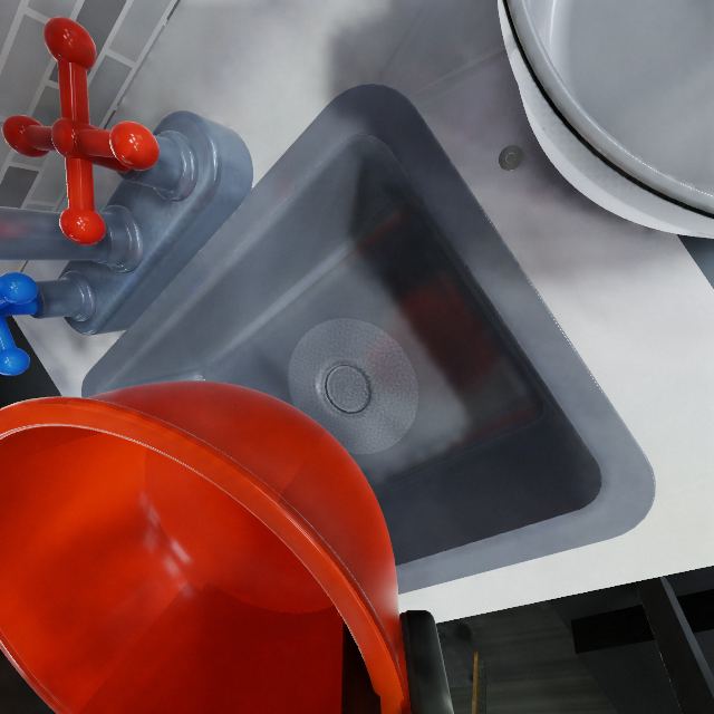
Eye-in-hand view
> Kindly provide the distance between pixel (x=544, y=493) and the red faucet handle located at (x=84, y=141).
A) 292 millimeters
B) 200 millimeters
B)
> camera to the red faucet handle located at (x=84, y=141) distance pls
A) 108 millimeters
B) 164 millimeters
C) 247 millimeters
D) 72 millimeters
A)
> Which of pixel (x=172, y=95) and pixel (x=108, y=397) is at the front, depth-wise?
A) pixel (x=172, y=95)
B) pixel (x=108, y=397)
B)
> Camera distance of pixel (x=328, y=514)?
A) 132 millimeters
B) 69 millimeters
B)
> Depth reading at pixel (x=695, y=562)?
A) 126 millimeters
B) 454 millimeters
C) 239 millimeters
A)
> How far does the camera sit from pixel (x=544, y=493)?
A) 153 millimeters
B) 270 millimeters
A)
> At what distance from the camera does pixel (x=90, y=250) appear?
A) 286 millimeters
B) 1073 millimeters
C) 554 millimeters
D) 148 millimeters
D)
